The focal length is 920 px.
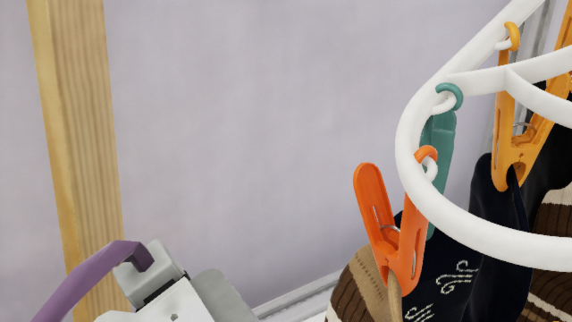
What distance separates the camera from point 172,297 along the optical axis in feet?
0.956

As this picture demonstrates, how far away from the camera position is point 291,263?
36.70 inches

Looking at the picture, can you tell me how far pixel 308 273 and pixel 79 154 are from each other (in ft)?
1.512

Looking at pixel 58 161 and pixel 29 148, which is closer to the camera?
pixel 58 161

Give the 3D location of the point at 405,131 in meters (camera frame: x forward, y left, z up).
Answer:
(0.338, -0.044, 0.011)

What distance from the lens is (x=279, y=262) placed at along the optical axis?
36.19 inches

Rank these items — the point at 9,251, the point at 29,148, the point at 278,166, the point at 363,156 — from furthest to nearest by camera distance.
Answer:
the point at 363,156 → the point at 278,166 → the point at 9,251 → the point at 29,148

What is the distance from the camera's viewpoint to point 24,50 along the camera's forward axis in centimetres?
62.1

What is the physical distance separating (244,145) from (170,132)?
82 mm

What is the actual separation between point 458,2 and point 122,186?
1.169ft

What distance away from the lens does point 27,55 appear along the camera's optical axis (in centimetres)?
62.4

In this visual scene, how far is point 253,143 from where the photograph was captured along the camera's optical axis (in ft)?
2.627

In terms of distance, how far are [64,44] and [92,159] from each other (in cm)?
8.8

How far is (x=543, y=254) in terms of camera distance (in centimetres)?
28.2

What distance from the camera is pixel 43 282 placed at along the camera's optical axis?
0.750 meters

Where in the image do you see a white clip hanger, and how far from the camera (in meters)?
(437, 139), 0.371 meters

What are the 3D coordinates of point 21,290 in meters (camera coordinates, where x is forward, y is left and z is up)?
(0.741, 0.214, -0.105)

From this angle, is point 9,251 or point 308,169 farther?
point 308,169
